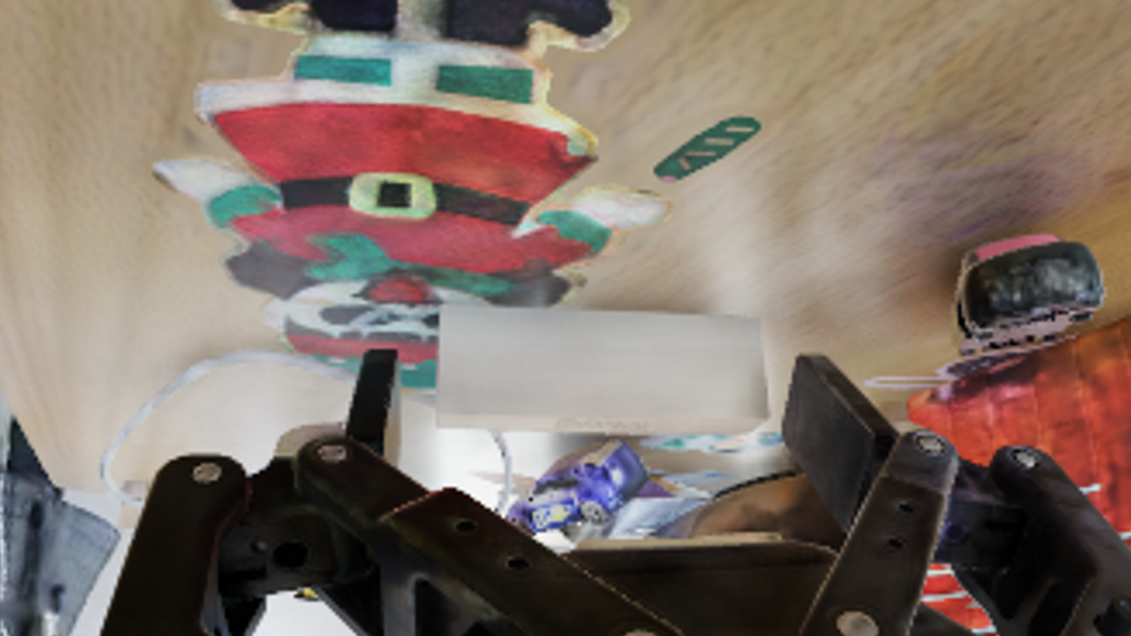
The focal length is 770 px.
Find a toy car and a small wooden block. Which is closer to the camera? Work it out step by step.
Toy car: pixel (579, 482), depth ≈ 27.9 cm
Small wooden block: pixel (527, 350), depth ≈ 17.1 cm
Depths: 17.1 < 27.9
Closer: small wooden block
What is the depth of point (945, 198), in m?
0.125
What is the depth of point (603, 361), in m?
0.171
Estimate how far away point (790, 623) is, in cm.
8.4
